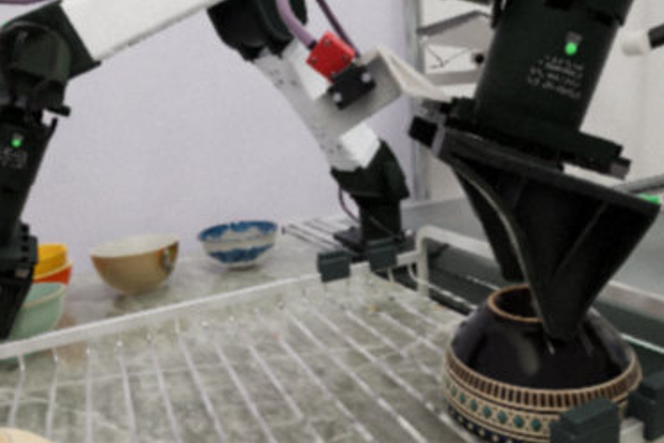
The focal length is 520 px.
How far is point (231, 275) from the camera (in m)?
0.743
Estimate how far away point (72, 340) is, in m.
0.412
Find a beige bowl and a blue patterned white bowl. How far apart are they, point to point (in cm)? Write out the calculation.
Beige bowl: pixel (147, 268), depth ≈ 66.8 cm
Blue patterned white bowl: pixel (238, 243), depth ≈ 71.4 cm
Difference in the image plane ≈ 11.2 cm
Depth difference = 71.4 − 66.8 = 4.6 cm
Straight-line distance = √(difference in the image plane² + depth difference²) = √(11.2² + 4.6²) = 12.1 cm
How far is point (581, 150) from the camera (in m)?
0.242
